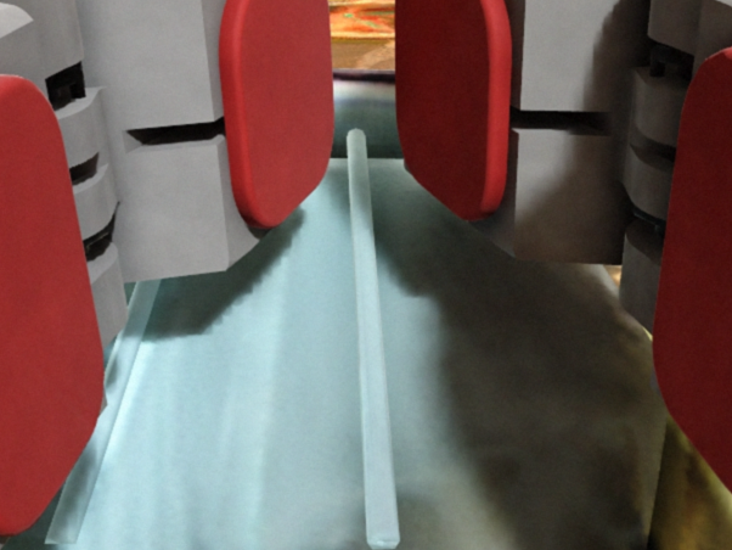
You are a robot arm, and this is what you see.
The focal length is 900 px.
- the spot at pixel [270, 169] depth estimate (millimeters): 110
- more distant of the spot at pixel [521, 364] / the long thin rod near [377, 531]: spot at pixel [521, 364]
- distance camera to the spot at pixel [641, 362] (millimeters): 124
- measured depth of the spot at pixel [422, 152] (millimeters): 123
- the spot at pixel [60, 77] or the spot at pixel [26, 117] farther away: spot at pixel [60, 77]
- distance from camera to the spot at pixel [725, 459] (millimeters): 67
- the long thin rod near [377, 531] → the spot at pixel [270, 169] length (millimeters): 45
